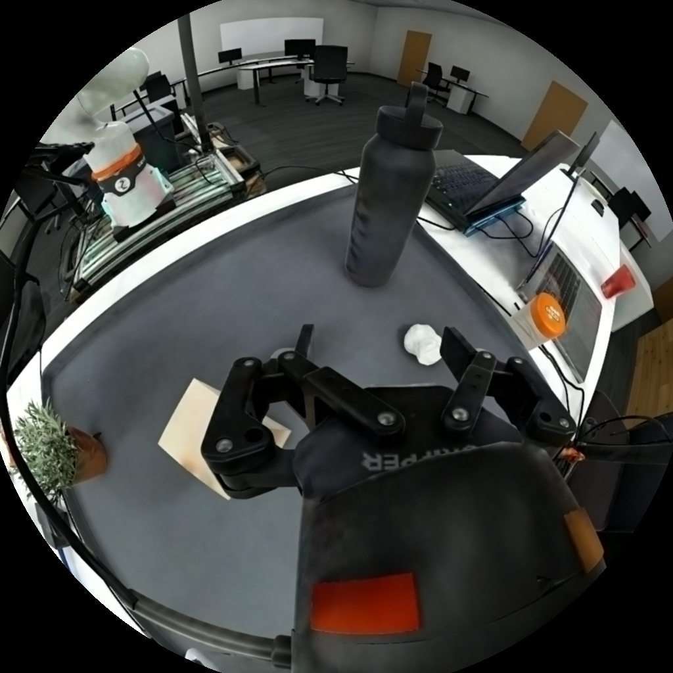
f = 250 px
[request] Check whether the surface at 426,277 lies at a greater depth than the silver laptop @ 550,260. Yes or no?
[reply] no
[request] What depth does the camera see the potted plant @ 91,459 at? Measure in mm.
[reply] From where the picture was taken, the potted plant @ 91,459 is about 181 mm away.
[request] Looking at this photo, what's the depth of the jar @ 527,336? Measure in mm.
[reply] The jar @ 527,336 is at a depth of 305 mm.
[request] Report the depth value at the black flask @ 377,244. Measure in mm.
[reply] In this image, the depth of the black flask @ 377,244 is roughly 267 mm.
[request] depth of the surface at 128,377
Measure in mm.
[reply] Along the camera's viewing axis, the surface at 128,377 is 273 mm out.
[request] I want to know how far the black laptop @ 475,194 is from the camera. Measure in mm.
[reply] The camera depth at the black laptop @ 475,194 is 464 mm.
[request] Can you tell how far the surface at 566,276 is from the camera? Measure in mm.
[reply] Along the camera's viewing axis, the surface at 566,276 is 419 mm out.
[request] From the camera, how far is the surface at 130,457? Measure in mm.
[reply] The range from the camera to the surface at 130,457 is 229 mm.
